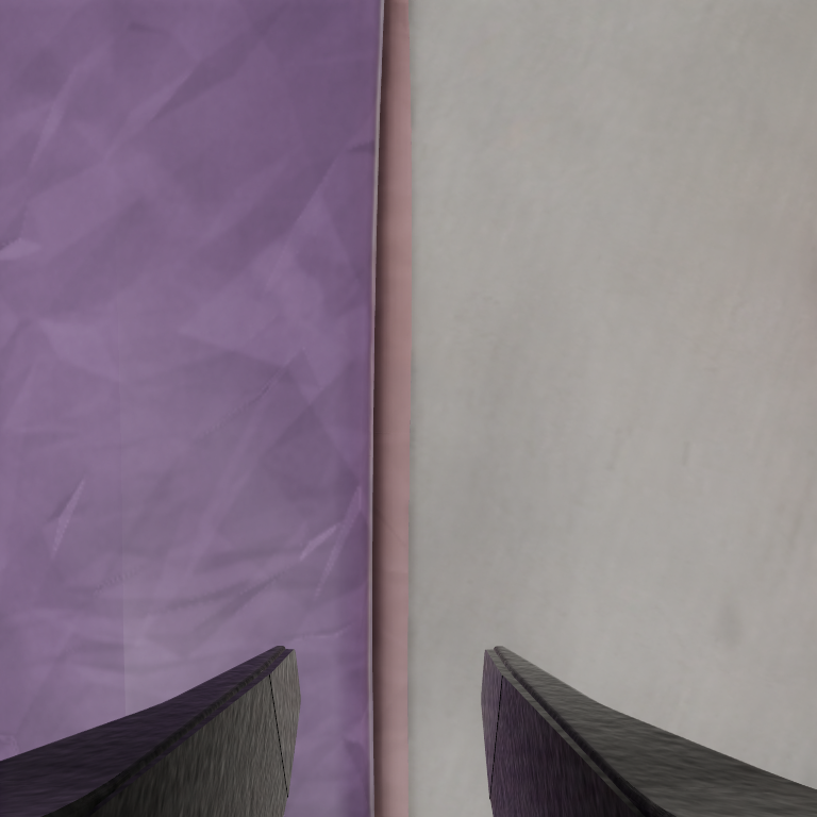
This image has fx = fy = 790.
- forward distance from fingertips along the gripper's axis to the spot at (612,520): 2.5 in
- forward distance from fingertips along the gripper's axis to the spot at (417,507): 2.6 in
- forward distance from fingertips along the gripper's axis to the spot at (134,488): 2.4 in
